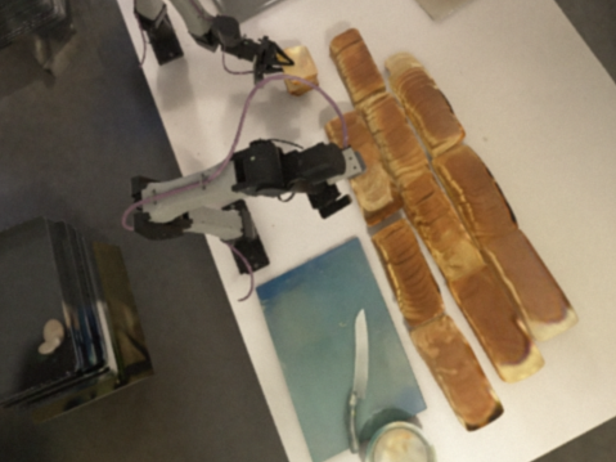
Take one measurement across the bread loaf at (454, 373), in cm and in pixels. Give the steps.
Physical size ≈ 11.2 cm
Opposite edges: (437, 384), (478, 359)
Apparent size = √((478 - 437)² + (384 - 359)²) = 48 px
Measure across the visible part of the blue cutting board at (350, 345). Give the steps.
Physical size ≈ 30.5 cm
Opposite edges: (283, 372), (396, 327)
Apparent size = √((396 - 283)² + (372 - 327)²) = 122 px
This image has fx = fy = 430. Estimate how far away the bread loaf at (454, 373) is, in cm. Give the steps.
Depth = focal length × physical size / apparent size = 430 × 11.2 / 48 = 100.3 cm
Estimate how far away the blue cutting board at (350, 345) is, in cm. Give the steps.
Depth = focal length × physical size / apparent size = 430 × 30.5 / 122 = 107.5 cm
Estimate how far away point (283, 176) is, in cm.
72.0
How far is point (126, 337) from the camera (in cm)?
176.4
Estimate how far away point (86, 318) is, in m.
1.604
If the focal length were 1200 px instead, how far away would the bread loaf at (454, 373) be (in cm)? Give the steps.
Depth = focal length × physical size / apparent size = 1200 × 11.2 / 48 = 280.0 cm
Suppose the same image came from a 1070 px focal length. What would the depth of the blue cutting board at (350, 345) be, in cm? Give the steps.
Depth = focal length × physical size / apparent size = 1070 × 30.5 / 122 = 267.5 cm
